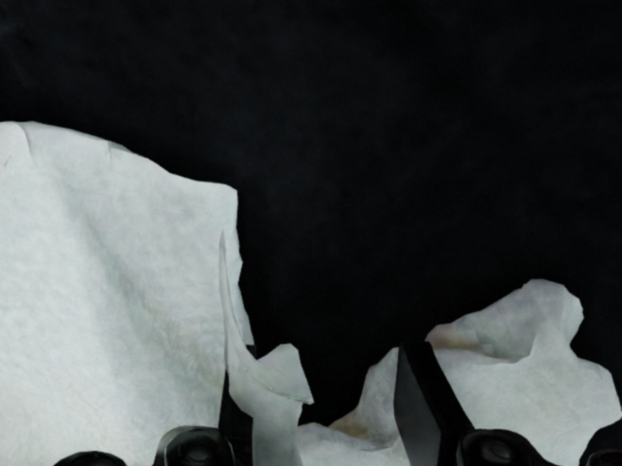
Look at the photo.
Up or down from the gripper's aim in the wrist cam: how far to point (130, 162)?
Up: 4.6 cm.
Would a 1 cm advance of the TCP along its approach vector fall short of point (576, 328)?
Yes.
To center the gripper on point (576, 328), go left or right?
Right.
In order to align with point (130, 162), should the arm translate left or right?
Left.
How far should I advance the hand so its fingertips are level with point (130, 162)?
2.7 cm.
